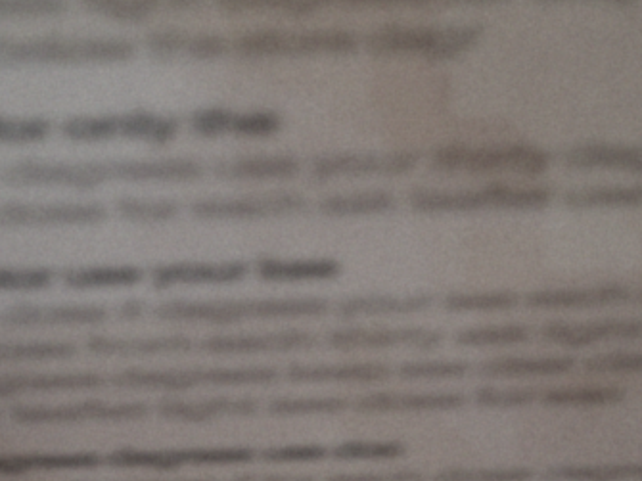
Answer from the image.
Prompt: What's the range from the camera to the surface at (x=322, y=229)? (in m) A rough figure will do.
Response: 0.07

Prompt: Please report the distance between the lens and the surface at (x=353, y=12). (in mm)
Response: 60

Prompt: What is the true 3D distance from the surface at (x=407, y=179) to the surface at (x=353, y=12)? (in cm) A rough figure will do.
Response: 1

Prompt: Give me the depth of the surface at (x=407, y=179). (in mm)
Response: 67

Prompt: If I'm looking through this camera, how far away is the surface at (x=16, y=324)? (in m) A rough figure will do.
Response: 0.07

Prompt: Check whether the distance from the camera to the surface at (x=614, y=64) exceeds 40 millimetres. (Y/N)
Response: Y.

